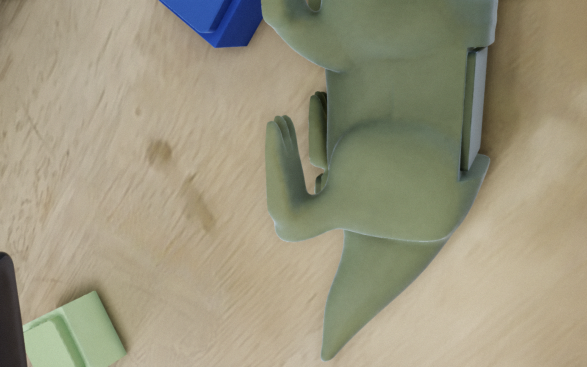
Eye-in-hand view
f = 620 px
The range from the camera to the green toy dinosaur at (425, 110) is 6 inches.
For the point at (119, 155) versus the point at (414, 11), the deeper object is the point at (119, 155).
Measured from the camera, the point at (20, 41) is 11 inches away.
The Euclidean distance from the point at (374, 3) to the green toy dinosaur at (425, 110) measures 1 inch.
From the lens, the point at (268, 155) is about 7 inches away.
